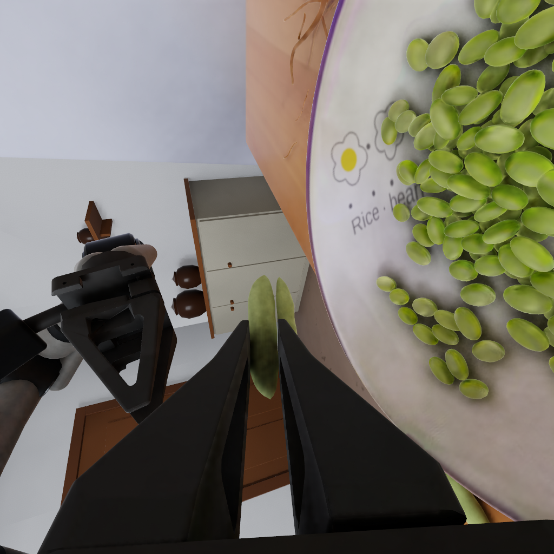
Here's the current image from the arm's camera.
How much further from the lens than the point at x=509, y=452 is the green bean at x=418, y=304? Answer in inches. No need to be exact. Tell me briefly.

Around 2 in, I think.

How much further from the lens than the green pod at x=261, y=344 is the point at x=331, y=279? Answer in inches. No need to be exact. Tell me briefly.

Around 3 in, I think.

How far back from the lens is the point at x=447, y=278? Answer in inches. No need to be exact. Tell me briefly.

Looks like 5 in.

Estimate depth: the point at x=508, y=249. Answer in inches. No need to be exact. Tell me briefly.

It's about 4 in away.

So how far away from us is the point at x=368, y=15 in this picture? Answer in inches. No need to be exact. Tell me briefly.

Close to 5 in.

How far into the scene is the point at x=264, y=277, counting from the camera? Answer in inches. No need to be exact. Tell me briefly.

Roughly 5 in.

